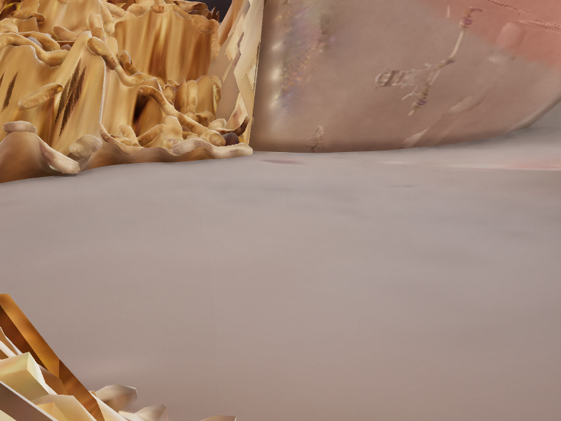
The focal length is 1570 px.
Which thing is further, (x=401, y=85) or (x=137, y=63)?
(x=137, y=63)

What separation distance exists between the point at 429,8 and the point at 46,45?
1.047 ft

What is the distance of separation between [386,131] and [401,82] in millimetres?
41

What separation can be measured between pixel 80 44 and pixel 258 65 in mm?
153

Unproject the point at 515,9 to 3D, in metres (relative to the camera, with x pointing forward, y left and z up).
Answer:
(1.291, -0.193, 0.166)

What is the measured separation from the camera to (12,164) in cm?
119.2

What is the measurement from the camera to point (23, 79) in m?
1.252

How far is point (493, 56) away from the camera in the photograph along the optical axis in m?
1.283

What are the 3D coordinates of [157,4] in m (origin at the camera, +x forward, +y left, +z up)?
(1.435, 0.113, 0.188)

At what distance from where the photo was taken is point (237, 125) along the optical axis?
4.325 ft

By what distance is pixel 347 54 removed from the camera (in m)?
1.292

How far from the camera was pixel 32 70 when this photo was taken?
49.74 inches

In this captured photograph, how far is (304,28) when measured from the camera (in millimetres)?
1326

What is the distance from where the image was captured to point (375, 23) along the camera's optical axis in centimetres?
129.5

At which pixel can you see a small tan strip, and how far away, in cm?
(32, 98), 124.1 cm

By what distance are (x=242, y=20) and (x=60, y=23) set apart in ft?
0.522

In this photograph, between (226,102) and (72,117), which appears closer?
(72,117)
